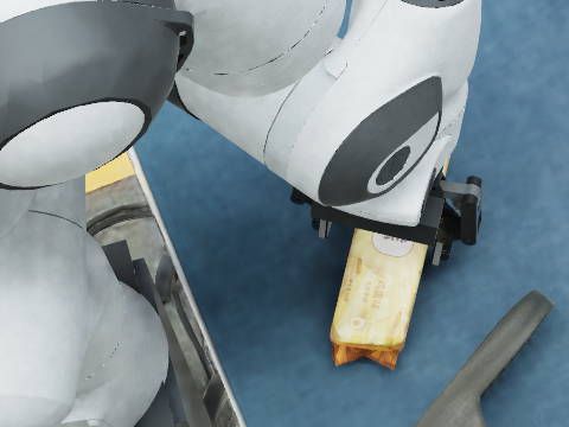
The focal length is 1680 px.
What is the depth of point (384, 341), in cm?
131.7
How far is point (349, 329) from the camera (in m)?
1.32
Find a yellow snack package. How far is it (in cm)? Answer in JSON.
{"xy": [396, 261], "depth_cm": 133.4}
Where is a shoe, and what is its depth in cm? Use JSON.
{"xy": [525, 320], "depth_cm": 127.2}
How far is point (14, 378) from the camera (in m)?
0.95
